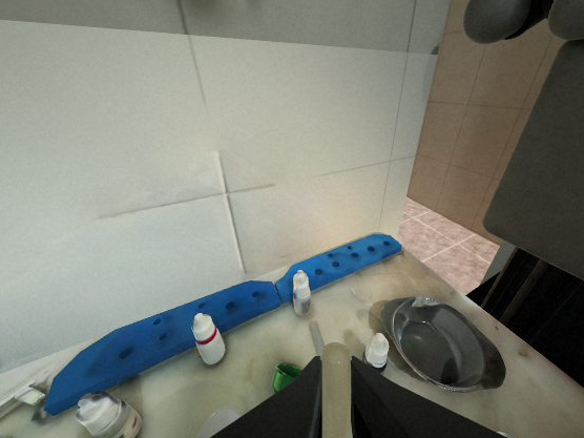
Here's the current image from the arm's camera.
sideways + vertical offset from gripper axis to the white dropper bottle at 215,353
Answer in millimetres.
Left 111mm, down 75mm
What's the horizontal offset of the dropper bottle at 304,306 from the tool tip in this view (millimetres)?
Left 25mm
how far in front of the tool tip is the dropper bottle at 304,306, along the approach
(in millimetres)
181mm
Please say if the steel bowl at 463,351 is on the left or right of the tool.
Right
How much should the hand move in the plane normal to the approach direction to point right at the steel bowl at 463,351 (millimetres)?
Right 147mm, down 80mm
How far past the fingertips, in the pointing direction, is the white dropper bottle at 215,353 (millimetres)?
140mm
